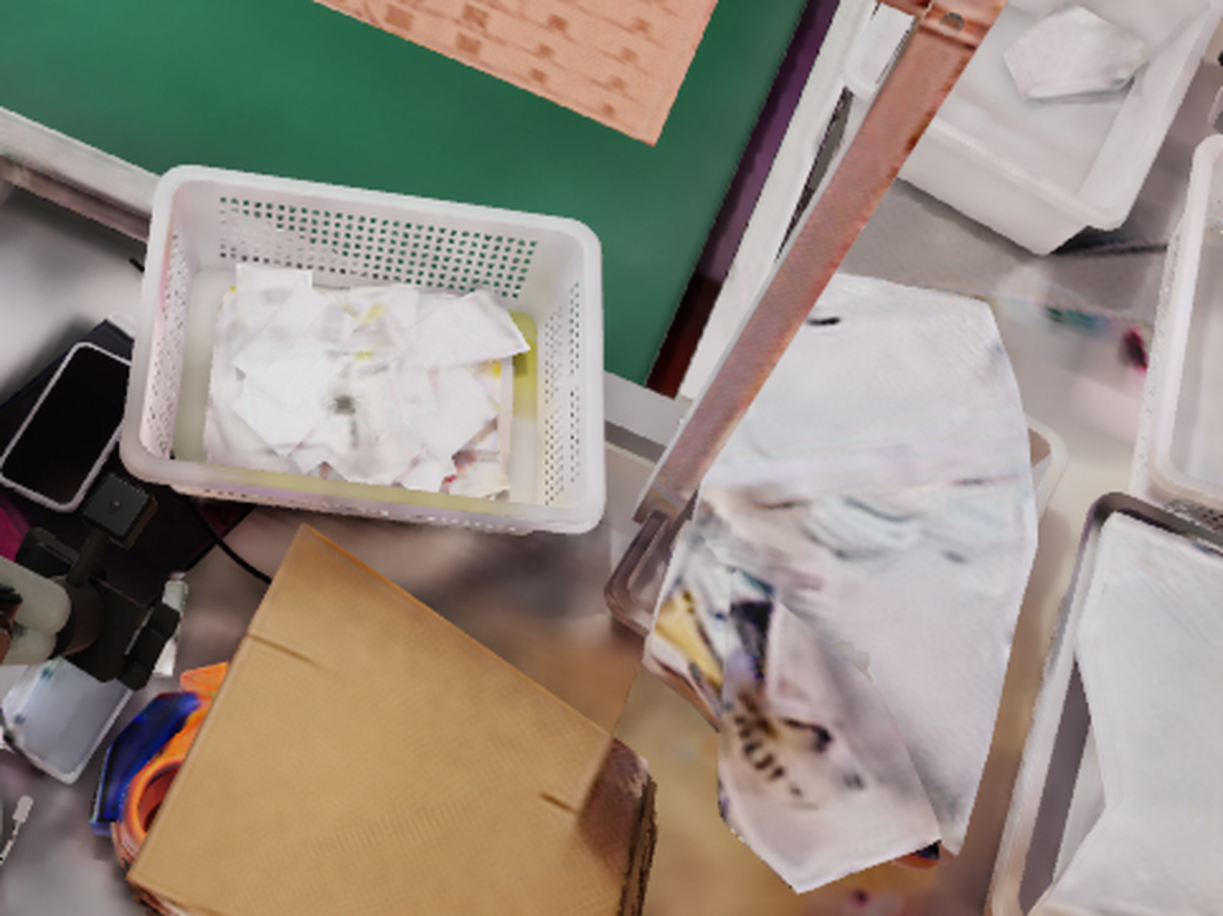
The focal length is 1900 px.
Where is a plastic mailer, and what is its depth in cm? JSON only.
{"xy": [856, 795], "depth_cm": 150.8}
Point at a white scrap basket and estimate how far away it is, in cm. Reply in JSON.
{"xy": [549, 275], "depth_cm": 174.9}
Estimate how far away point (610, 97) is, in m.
1.24
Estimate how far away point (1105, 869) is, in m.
1.52
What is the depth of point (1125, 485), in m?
1.87
